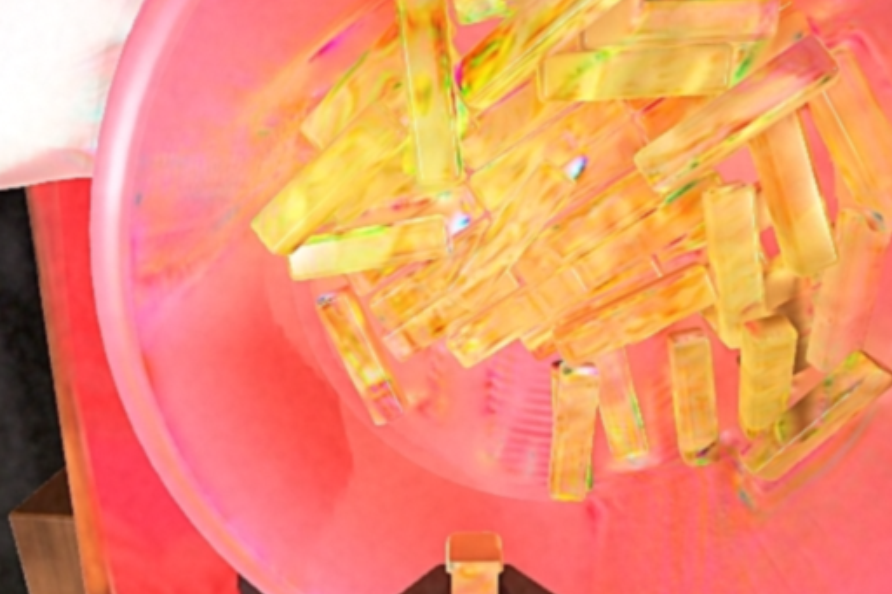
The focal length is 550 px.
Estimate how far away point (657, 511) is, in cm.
14.8
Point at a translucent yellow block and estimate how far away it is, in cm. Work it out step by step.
Location: (523, 47)
Edges: (526, 0), (564, 43)
Size in the image = √((564 − 526)² + (43 − 0)²) = 57 px
Real size ≈ 1.0 cm
Distance = focal length × real size / size in the image = 550 × 1.0 / 57 = 9.6 cm
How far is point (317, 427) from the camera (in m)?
0.137
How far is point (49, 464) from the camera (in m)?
0.462
